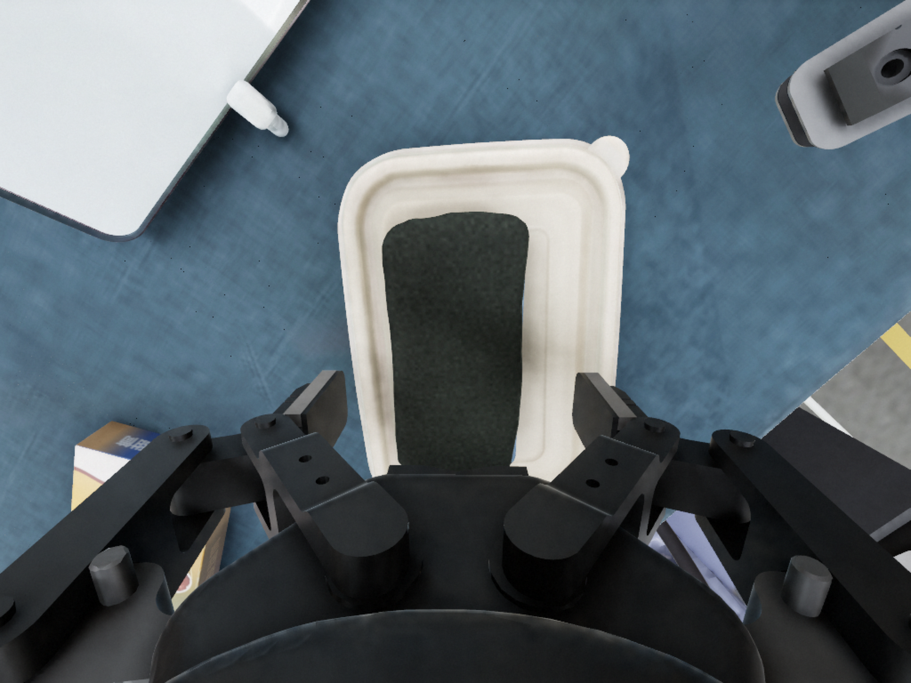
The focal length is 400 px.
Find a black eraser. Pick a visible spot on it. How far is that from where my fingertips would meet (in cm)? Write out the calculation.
Where the fingertips would meet: pixel (459, 389), depth ≈ 15.6 cm
Black eraser: pixel (449, 424), depth ≈ 17.5 cm
Ahead = object depth - fingertip depth = 17.5 - 15.6 = 1.9 cm
Right of the fingertips ≈ -0.4 cm
Down from the fingertips ≈ 1.8 cm
Straight-line distance = √(ahead² + right² + down²) = √(1.9² + (-0.4)² + 1.8²) = 2.6 cm
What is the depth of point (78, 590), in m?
0.061
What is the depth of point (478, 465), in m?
0.181
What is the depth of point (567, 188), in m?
0.168
